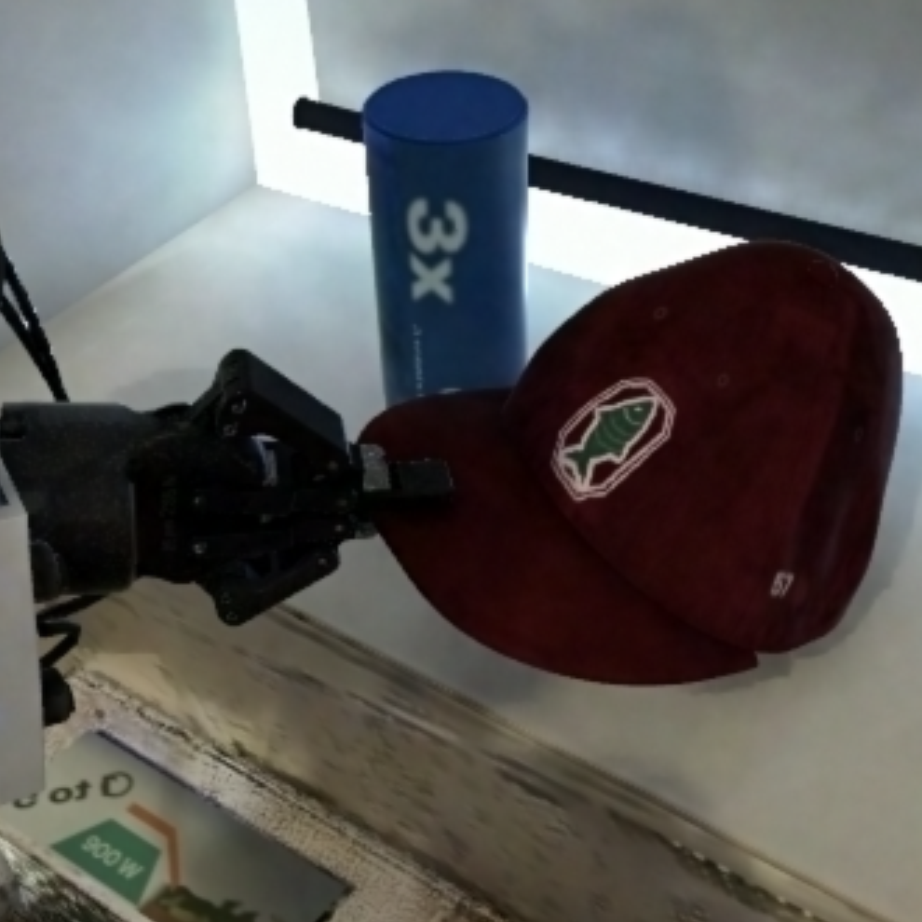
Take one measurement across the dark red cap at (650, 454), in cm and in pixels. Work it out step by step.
Physical size ~ 16.8 cm
Edges: (573, 313), (758, 653)
Size in pixels = sqrt((758 - 573)**2 + (653 - 313)**2) = 387 px
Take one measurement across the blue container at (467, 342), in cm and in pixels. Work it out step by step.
Physical size ~ 7.4 cm
Edges: (374, 264), (527, 258)
Size in pixels = sqrt((527 - 374)**2 + (264 - 258)**2) = 153 px
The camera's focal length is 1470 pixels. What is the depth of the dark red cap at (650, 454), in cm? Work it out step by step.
Depth = focal length * physical size / size in pixels = 1470 * 16.8 / 387 = 63.8 cm
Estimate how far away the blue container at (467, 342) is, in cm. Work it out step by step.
Depth = focal length * physical size / size in pixels = 1470 * 7.4 / 153 = 71.1 cm
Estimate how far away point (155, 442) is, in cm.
55.0
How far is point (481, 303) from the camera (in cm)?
70.5
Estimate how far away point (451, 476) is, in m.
0.614
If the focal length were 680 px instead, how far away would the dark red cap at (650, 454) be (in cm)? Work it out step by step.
Depth = focal length * physical size / size in pixels = 680 * 16.8 / 387 = 29.5 cm
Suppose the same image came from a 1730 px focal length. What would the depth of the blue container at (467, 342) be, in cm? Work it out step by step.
Depth = focal length * physical size / size in pixels = 1730 * 7.4 / 153 = 83.7 cm
